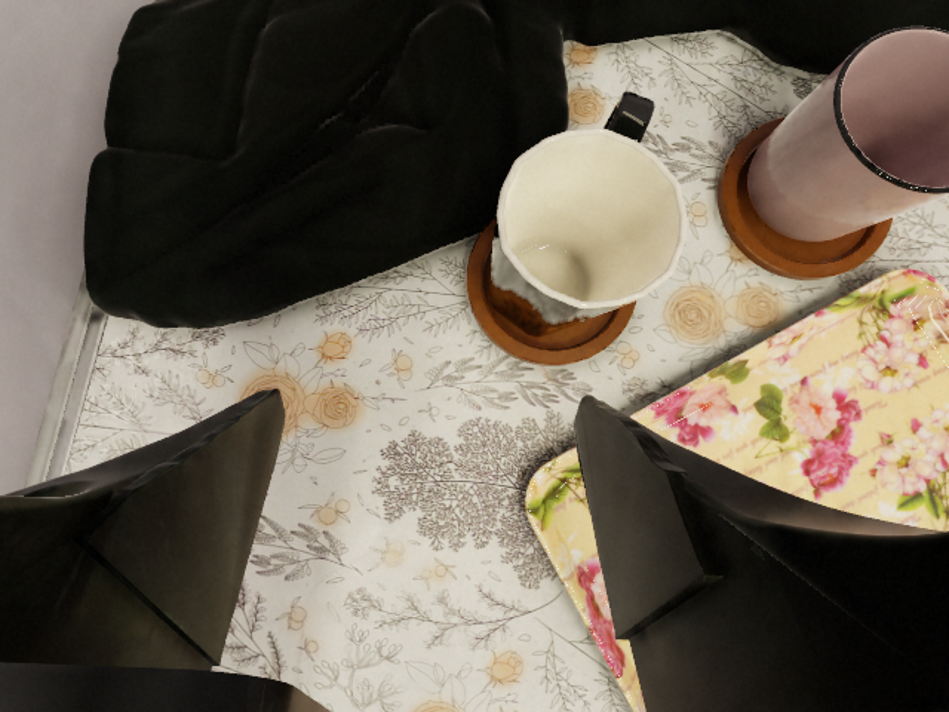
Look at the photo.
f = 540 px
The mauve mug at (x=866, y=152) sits 37.3cm from the gripper's fingertips.
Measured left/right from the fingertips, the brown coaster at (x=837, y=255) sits 25.9cm right.
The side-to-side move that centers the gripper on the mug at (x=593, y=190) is 8.1cm right.
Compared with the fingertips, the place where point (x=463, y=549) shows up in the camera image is lower.
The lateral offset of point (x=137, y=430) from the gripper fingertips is 18.9cm left.
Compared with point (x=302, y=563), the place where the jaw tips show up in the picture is higher.
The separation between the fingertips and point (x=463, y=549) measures 21.8cm.
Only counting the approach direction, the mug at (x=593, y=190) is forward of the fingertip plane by 16.2cm.
